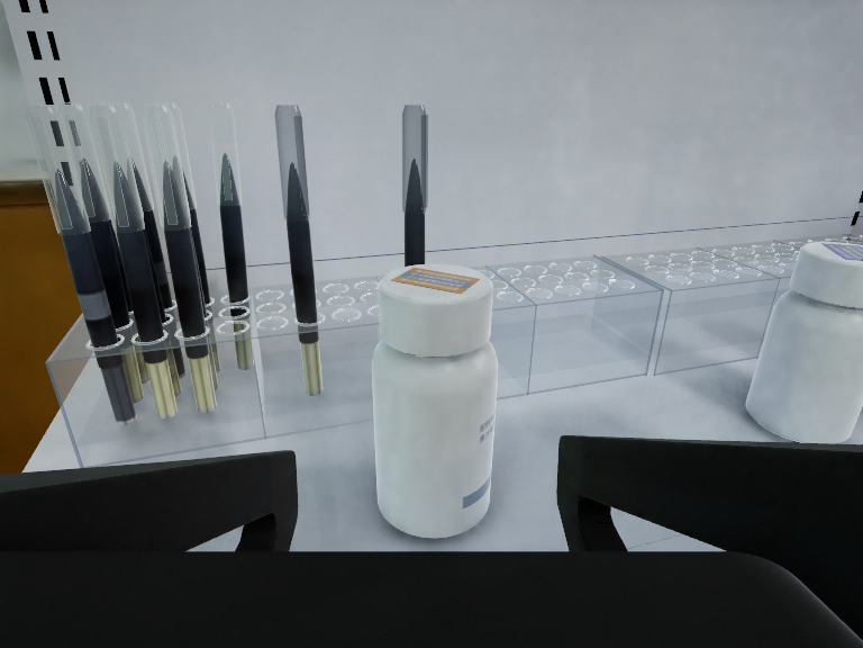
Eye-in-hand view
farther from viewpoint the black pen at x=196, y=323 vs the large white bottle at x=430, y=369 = black pen
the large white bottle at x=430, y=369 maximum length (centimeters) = 10.0
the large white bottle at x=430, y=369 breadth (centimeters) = 4.4
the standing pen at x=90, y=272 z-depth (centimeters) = 21.3
